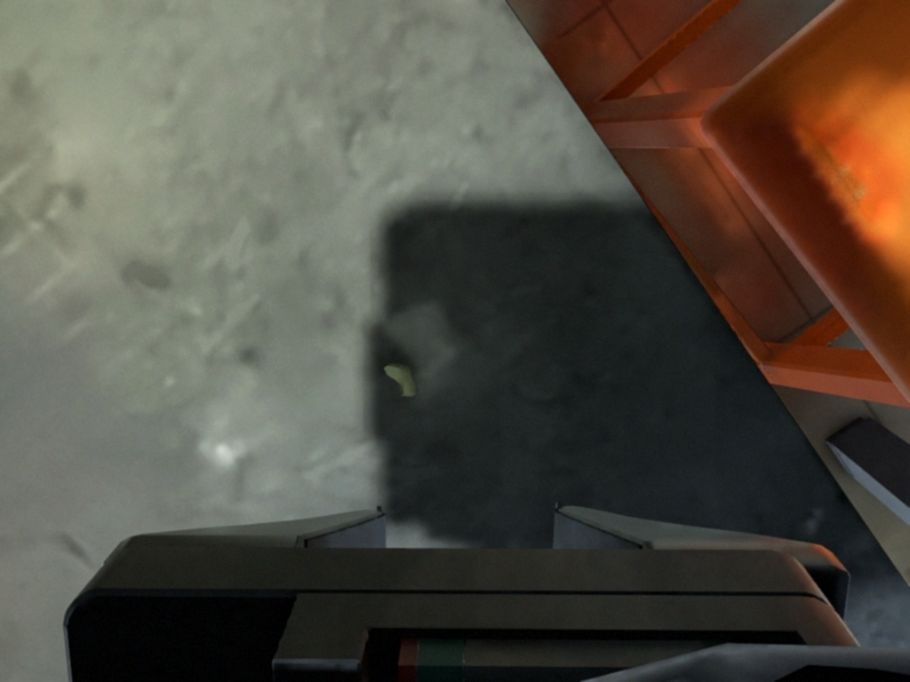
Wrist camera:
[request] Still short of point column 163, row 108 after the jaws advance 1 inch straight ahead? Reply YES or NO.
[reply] YES
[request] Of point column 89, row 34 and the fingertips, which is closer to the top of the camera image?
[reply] point column 89, row 34
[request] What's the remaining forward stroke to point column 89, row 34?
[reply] 1.4 inches
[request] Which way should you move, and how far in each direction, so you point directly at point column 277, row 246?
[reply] left: 1.5 inches, up: 1.9 inches
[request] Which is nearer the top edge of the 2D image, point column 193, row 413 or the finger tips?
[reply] point column 193, row 413
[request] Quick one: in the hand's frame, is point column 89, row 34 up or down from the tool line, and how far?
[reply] up: 3.5 inches
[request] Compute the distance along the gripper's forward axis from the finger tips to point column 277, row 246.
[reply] 1.4 inches
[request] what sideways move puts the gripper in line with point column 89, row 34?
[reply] left: 2.8 inches
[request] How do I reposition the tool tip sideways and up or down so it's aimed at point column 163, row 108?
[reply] left: 2.3 inches, up: 2.9 inches
